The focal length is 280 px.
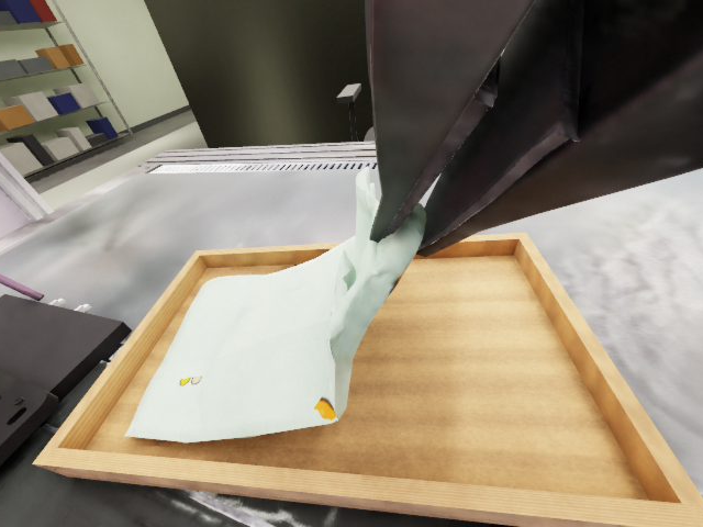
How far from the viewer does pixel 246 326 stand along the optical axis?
191mm

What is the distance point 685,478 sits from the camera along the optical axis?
0.116 meters

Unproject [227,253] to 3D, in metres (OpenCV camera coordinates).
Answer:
(-0.120, -0.010, 0.267)

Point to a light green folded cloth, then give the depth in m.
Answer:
(254, 345), 0.163 m

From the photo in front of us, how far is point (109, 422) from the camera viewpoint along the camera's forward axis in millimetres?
172

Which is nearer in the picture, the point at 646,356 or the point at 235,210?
the point at 646,356

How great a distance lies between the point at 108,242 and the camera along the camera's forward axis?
1.198 ft

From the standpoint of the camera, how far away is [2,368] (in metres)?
0.208

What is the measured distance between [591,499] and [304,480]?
0.373ft

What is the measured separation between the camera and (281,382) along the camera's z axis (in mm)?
133

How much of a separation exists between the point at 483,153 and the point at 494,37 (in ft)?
0.122

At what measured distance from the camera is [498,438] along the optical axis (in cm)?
14.6

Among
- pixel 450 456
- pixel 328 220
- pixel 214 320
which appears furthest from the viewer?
pixel 328 220

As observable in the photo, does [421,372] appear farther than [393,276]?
Yes

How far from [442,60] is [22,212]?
2.336 feet

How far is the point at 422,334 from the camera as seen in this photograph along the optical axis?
19.6cm

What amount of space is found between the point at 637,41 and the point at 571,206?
1.040 ft

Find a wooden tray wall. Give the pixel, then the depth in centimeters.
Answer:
(601,370), 15.0 centimeters

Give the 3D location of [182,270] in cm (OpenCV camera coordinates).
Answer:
(-15.7, 0.7, 25.4)
